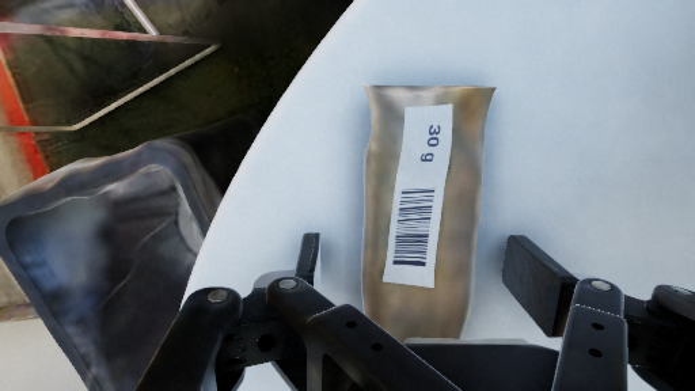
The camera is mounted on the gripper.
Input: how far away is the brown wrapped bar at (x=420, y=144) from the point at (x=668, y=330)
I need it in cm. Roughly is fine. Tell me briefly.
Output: Straight line: 9 cm.
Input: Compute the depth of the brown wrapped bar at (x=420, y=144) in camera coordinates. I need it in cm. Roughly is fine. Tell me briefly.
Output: Around 13 cm.
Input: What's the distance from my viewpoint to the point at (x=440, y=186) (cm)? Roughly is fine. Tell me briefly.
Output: 13 cm or so.
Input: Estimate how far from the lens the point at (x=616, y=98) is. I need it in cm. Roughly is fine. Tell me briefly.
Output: Somewhere near 14 cm.
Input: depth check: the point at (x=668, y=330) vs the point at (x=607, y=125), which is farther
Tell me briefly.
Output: The more distant is the point at (x=607, y=125).
